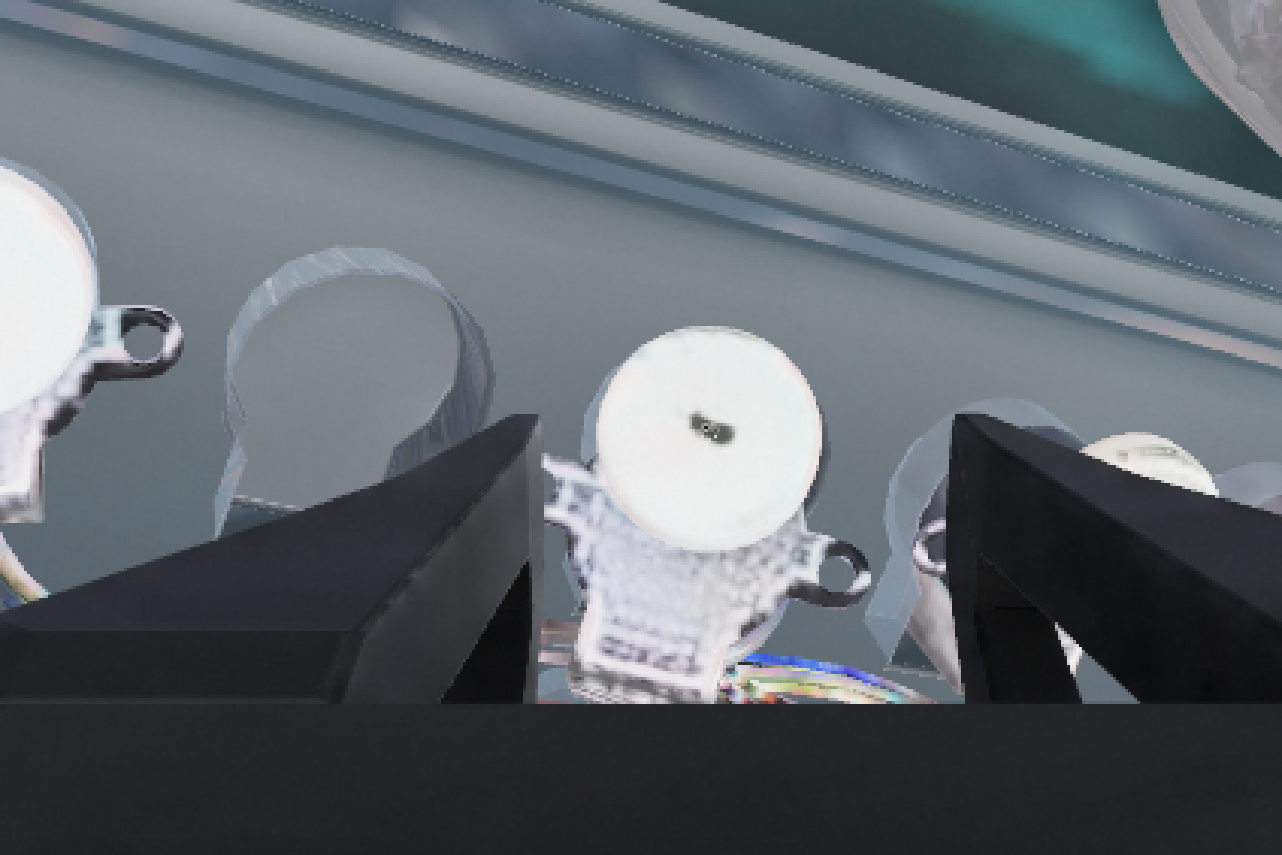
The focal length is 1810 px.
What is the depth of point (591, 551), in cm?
18.0
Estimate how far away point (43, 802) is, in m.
0.073
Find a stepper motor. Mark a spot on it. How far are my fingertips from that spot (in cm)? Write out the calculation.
Where the fingertips would meet: pixel (746, 479), depth ≈ 15.9 cm
Stepper motor: pixel (718, 521), depth ≈ 17.2 cm
Ahead = object depth - fingertip depth = 17.2 - 15.9 = 1.3 cm
Right of the fingertips ≈ -0.2 cm
Down from the fingertips ≈ 0.6 cm
Distance = √(ahead² + right² + down²) = √(1.3² + (-0.2)² + 0.6²) = 1.4 cm
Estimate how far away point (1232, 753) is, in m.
0.075
